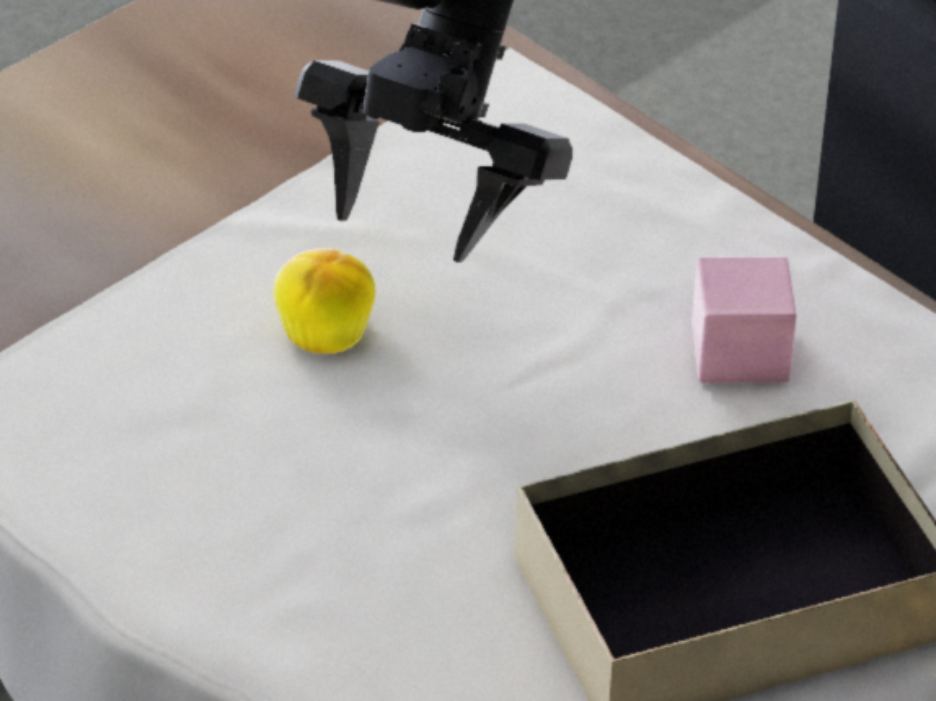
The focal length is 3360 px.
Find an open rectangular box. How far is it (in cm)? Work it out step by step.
Location: (710, 587)
Opposite edges: (544, 615), (927, 507)
Size in pixels = sqrt((927 - 544)**2 + (615 - 507)**2) = 398 px
Real size ~ 25.3 cm
Depth = focal length * real size / size in pixels = 3360 * 25.3 / 398 = 213.6 cm
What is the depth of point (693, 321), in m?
2.321
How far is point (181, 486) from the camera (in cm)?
220.7
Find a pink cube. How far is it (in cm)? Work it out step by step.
Location: (729, 325)
Opposite edges: (744, 257), (744, 383)
Size in pixels = 383 - 257 = 126 px
Real size ~ 8.5 cm
Depth = focal length * real size / size in pixels = 3360 * 8.5 / 126 = 226.7 cm
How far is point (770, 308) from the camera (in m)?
2.258
